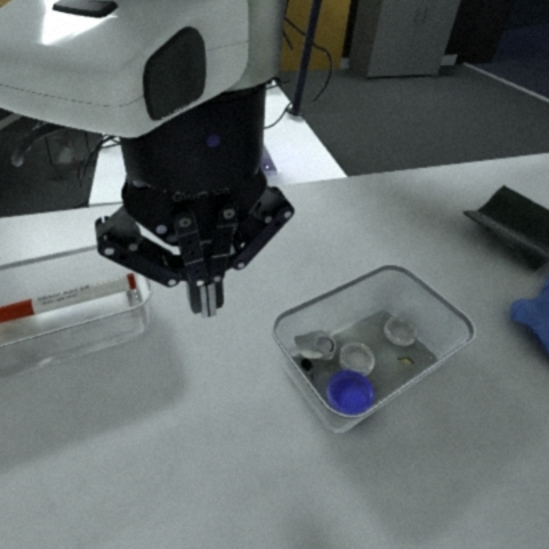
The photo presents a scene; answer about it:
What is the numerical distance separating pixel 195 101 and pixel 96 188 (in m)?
0.79

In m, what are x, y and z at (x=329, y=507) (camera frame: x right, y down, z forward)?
(0.039, 0.165, 0.304)

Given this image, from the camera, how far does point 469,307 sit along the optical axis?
1.487 ft

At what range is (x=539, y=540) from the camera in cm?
29.9

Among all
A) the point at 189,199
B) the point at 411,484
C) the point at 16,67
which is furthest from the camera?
the point at 411,484

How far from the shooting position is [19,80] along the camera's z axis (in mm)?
103

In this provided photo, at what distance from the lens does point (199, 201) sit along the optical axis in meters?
0.22

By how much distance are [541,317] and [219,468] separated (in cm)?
36.5

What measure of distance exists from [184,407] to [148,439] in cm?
3.6

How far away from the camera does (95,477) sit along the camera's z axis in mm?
306

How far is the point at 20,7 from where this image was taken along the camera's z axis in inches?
4.55

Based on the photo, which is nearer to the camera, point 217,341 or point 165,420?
point 165,420

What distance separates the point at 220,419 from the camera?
34.3 cm

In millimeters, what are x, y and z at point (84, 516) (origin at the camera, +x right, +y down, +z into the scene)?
(-132, 164, 289)

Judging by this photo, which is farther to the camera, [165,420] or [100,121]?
[165,420]

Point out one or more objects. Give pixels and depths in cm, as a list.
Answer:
- bottle cap [364,364]: 38.5 cm
- clear plastic container [432,345]: 40.6 cm

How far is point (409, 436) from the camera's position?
344 mm

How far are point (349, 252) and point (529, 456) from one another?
268 mm
